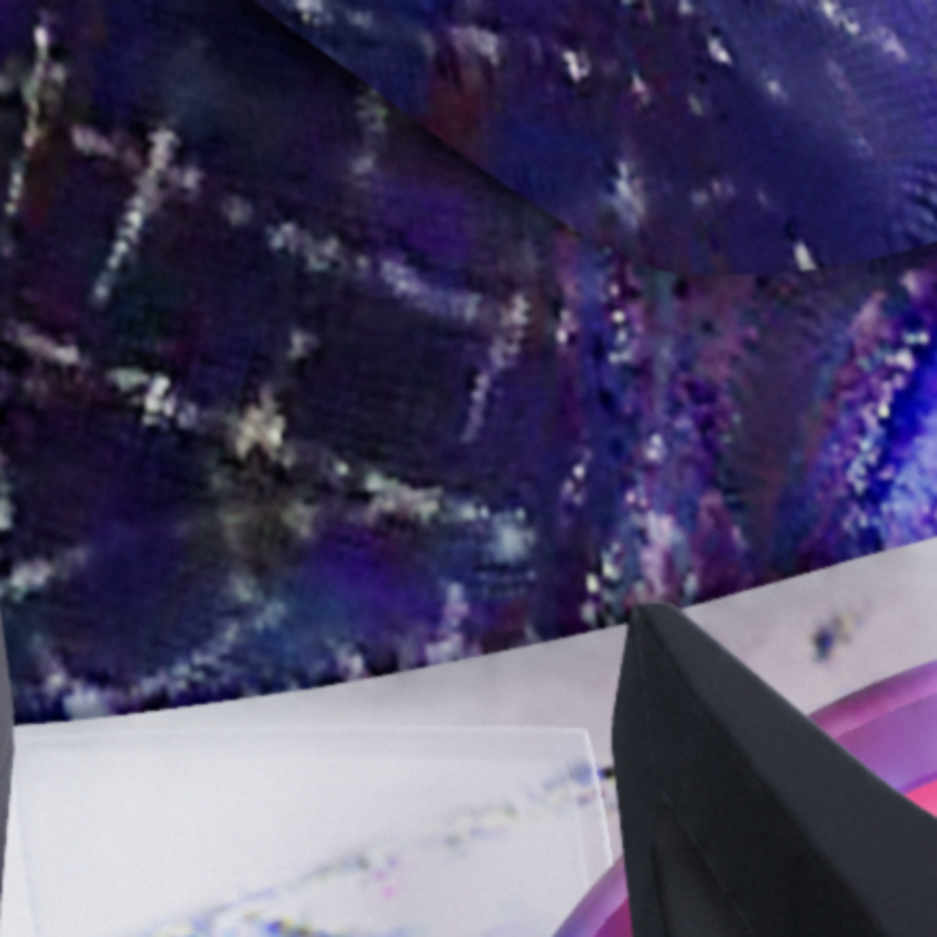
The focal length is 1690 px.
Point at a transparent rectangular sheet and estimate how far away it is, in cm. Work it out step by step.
Pixel: (214, 862)
Edges: (26, 877), (609, 850)
Apparent size = √((609 - 26)² + (877 - 850)²) = 584 px
Real size ≈ 8.6 cm
Distance = focal length · real size / apparent size = 1690 · 8.6 / 584 = 24.9 cm
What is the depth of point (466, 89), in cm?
21.9
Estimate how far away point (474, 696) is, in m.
0.250
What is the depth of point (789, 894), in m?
0.090
